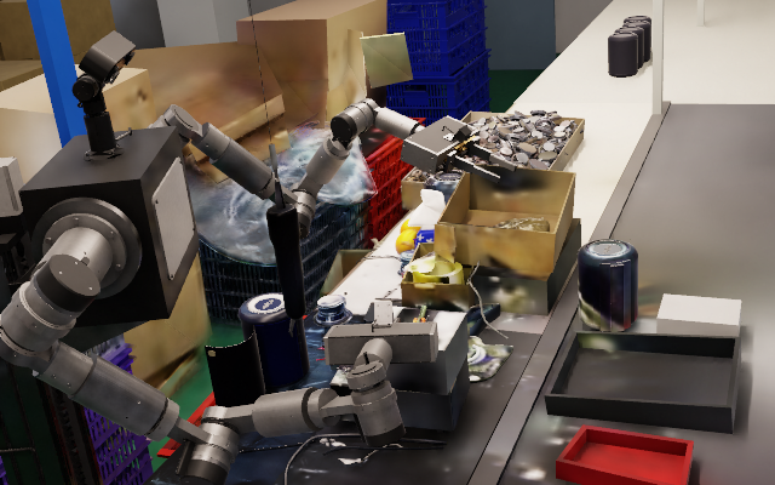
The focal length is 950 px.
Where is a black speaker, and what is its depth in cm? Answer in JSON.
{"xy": [598, 262], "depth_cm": 173.9}
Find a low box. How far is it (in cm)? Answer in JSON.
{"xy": [492, 284], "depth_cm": 189.4}
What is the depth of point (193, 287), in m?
3.323
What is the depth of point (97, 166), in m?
1.453
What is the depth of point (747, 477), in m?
1.367
